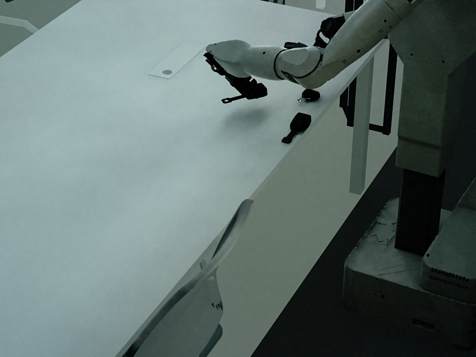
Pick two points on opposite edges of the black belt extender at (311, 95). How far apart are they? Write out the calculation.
Real size ≈ 6.4 cm
Opposite edges: (301, 95), (320, 95)
Apparent size = 320 - 301 = 19 px
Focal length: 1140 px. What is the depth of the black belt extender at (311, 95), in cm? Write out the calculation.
Depth = focal length × real size / apparent size = 1140 × 6.4 / 19 = 384.0 cm
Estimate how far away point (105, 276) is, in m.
3.118
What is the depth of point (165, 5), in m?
4.609
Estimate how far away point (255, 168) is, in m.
3.582
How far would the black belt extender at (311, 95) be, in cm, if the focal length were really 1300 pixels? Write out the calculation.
Depth = focal length × real size / apparent size = 1300 × 6.4 / 19 = 437.9 cm
